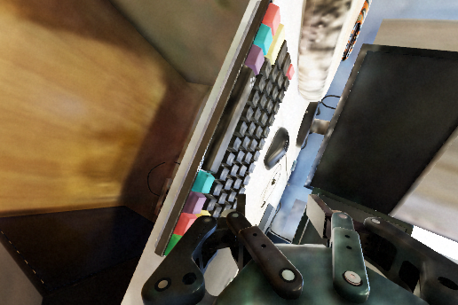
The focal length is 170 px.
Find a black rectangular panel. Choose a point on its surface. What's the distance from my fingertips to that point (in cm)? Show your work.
Where the fingertips would meet: pixel (276, 201), depth ≈ 16.9 cm
Black rectangular panel: pixel (367, 152), depth ≈ 64.0 cm
Ahead = object depth - fingertip depth = 64.0 - 16.9 = 47.1 cm
Right of the fingertips ≈ 43.2 cm
Down from the fingertips ≈ -11.7 cm
Distance = √(ahead² + right² + down²) = √(47.1² + 43.2² + (-11.7)²) = 65.0 cm
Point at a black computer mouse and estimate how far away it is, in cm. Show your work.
Position in the image: (273, 158)
Edges: (268, 170), (287, 129)
Span in the image = √((287 - 268)² + (170 - 129)²) = 45 px
Actual span ≈ 10.9 cm
Distance = focal length × actual span / span in the image = 170 × 10.9 / 45 = 41.2 cm
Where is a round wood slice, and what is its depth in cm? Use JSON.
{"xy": [322, 58], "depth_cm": 33.6}
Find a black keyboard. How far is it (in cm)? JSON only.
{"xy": [254, 82], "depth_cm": 18.9}
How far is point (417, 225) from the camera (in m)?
0.671
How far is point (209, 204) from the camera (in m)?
0.193
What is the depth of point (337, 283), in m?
0.067
